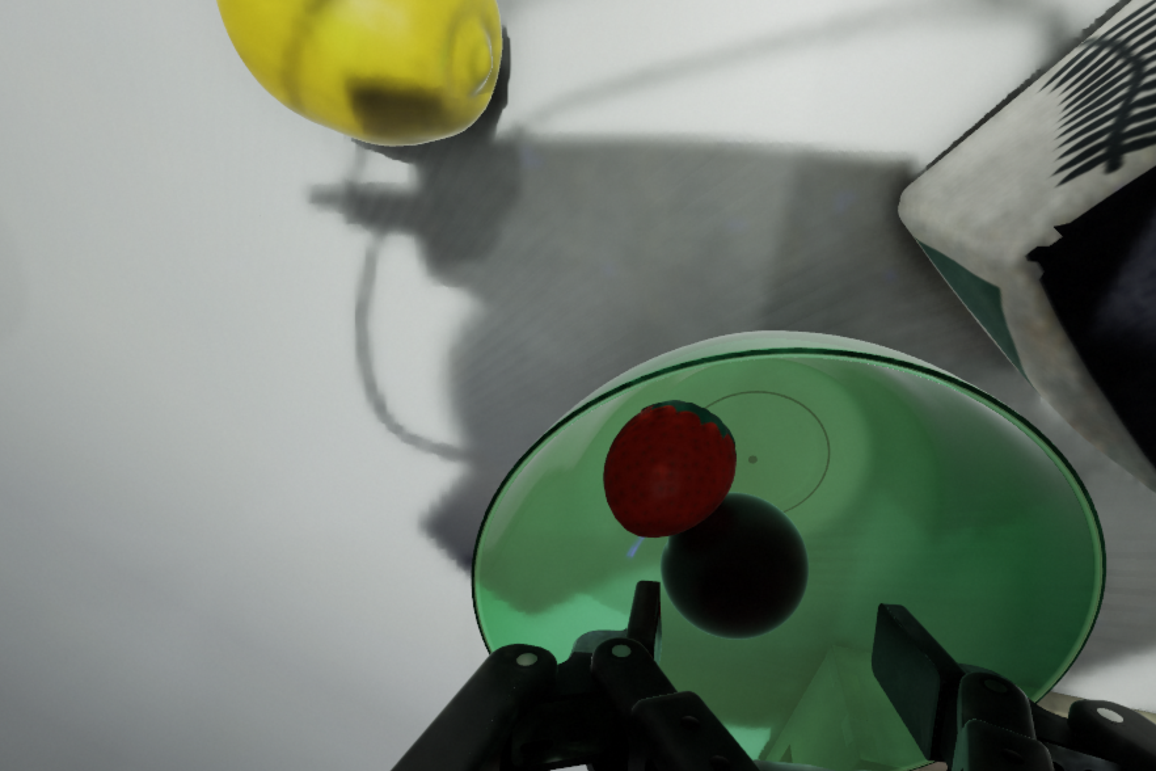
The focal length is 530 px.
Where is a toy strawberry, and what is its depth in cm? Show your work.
Position in the image: (687, 459)
Edges: (617, 519), (719, 417)
Size in the image = sqrt((719 - 617)^2 + (519 - 417)^2) = 144 px
Real size: about 4.7 cm
Depth = focal length * real size / size in the image = 530 * 4.7 / 144 = 17.3 cm
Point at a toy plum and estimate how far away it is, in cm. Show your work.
Position in the image: (758, 550)
Edges: (680, 614), (796, 528)
Size in the image = sqrt((796 - 680)^2 + (614 - 528)^2) = 144 px
Real size: about 5.0 cm
Depth = focal length * real size / size in the image = 530 * 5.0 / 144 = 18.4 cm
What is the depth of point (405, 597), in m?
0.27
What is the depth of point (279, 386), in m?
0.21
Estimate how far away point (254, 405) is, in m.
0.21
